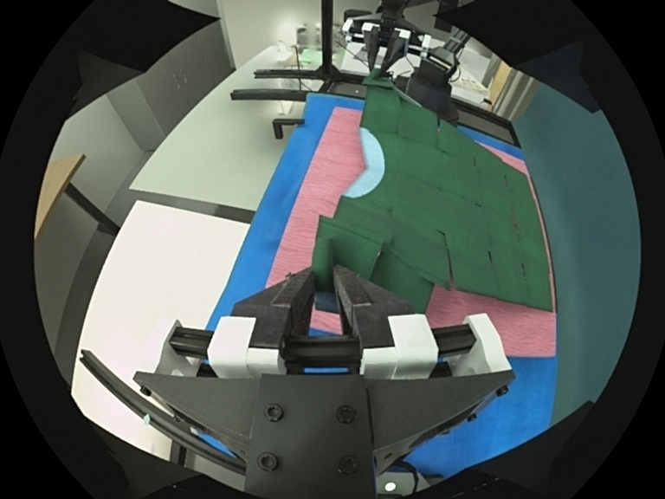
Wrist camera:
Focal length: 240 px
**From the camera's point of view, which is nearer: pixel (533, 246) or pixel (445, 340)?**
pixel (445, 340)

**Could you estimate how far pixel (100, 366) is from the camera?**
26.6 cm

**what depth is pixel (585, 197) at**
31.8 cm

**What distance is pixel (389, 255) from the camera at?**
19.5 cm

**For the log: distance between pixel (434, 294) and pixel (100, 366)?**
61.4 cm

